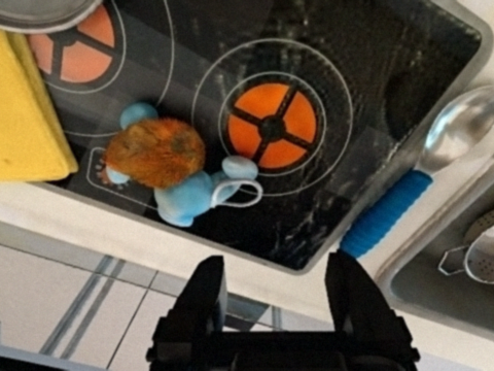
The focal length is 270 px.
[request] Looking down the gripper's axis, how far ahead of the tips is the plush toy at (x=137, y=147)? Give it in centimeters. Roughly is fine. Digits only.
[reply] 2
[request] Along the hand's up/down axis, how far is the plush toy at (x=137, y=147) from the gripper's pointing line? Give it in centimeters. Roughly is fine.
[reply] up: 6
[request] From the jaws, how far left or right is the plush toy at (x=137, y=147)? Give it in centimeters. Roughly is fine.
[reply] left: 7
[request] Give the sideways, vertical and forward/back distances from the fingertips to the spoon at (x=479, y=120). Give it in centimeters. Roughly is fine.
[reply] right: 12, then up: 6, then forward: 5
[request] How big is the gap between the gripper tips and the spot at (x=352, y=79)? Give it in centimeters. Roughly is fine. Digits only.
[reply] 10
[request] How far forward until the jaws are level with the spot at (x=234, y=133)? Give it in centimeters. Roughly is fine. Digits only.
[reply] 5
[request] As seen by the hand camera, should the hand move up or down to line up on the spot at (x=234, y=133)?
[reply] up
